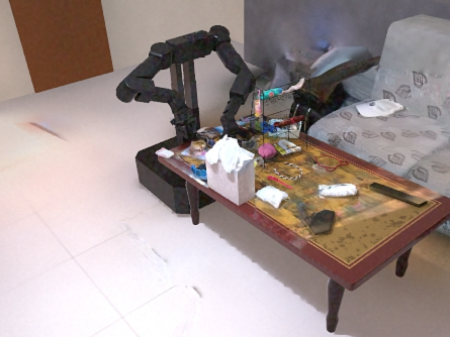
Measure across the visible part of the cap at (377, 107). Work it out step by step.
Actual size ≈ 29.6 cm
Opposite edges: (357, 109), (403, 106)
Size in pixels = √((403 − 357)² + (109 − 106)²) = 46 px
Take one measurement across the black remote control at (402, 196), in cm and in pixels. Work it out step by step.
Actual size ≈ 26.8 cm
Opposite edges: (369, 185), (425, 204)
Size in pixels = √((425 − 369)² + (204 − 185)²) = 59 px
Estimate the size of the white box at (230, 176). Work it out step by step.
Actual size ≈ 31.6 cm
Opposite edges: (230, 137), (230, 200)
Size in pixels = 200 − 137 = 63 px
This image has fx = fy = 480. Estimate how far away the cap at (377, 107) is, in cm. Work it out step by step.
Depth = focal length × actual size ÷ size in pixels = 480 × 29.6 ÷ 46 = 308.9 cm
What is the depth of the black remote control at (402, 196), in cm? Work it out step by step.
Depth = focal length × actual size ÷ size in pixels = 480 × 26.8 ÷ 59 = 218.0 cm
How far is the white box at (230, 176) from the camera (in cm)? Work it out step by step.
Depth = focal length × actual size ÷ size in pixels = 480 × 31.6 ÷ 63 = 240.8 cm
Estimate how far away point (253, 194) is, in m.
2.391
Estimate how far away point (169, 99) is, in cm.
256.8
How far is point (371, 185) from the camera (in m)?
2.381
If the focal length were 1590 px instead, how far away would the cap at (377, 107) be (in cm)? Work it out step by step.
Depth = focal length × actual size ÷ size in pixels = 1590 × 29.6 ÷ 46 = 1023.1 cm
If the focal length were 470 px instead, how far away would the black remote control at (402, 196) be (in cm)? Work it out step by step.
Depth = focal length × actual size ÷ size in pixels = 470 × 26.8 ÷ 59 = 213.5 cm
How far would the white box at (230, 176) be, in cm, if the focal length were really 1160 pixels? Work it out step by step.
Depth = focal length × actual size ÷ size in pixels = 1160 × 31.6 ÷ 63 = 581.8 cm
